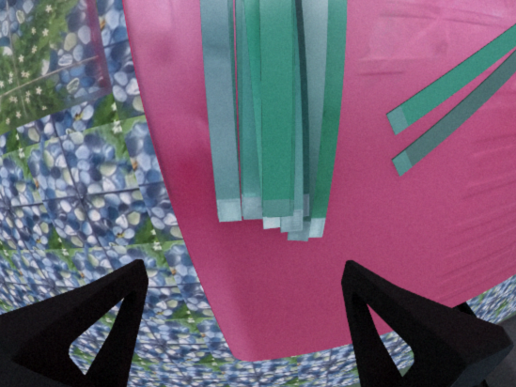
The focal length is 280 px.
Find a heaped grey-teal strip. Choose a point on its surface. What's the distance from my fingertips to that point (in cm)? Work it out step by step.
Where the fingertips would meet: pixel (243, 274), depth ~ 11.5 cm
Heaped grey-teal strip: pixel (216, 43), depth ~ 15.1 cm
Ahead = object depth - fingertip depth = 15.1 - 11.5 = 3.6 cm
Right of the fingertips ~ -1.7 cm
Down from the fingertips ~ -12.0 cm
Total distance = sqrt(ahead**2 + right**2 + down**2) = sqrt(3.6**2 + (-1.7)**2 + (-12.0)**2) = 12.6 cm
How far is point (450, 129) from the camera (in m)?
0.18
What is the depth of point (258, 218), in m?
0.20
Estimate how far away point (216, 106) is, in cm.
16.6
